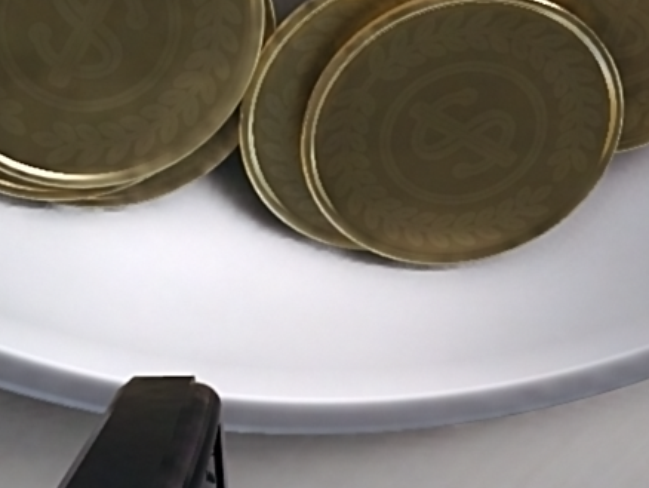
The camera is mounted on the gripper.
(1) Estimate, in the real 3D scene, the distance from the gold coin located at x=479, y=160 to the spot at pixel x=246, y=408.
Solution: About 3.6 cm, straight-line.
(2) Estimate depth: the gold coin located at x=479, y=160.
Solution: About 19.3 cm from the camera.
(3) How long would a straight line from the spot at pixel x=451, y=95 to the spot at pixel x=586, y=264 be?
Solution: About 2.9 cm, straight-line.
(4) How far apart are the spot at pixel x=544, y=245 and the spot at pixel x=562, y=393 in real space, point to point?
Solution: Somewhere around 1.7 cm.
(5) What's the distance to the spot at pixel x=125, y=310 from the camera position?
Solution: That's 18.9 cm.
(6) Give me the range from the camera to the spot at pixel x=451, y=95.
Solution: It's about 18.7 cm away.
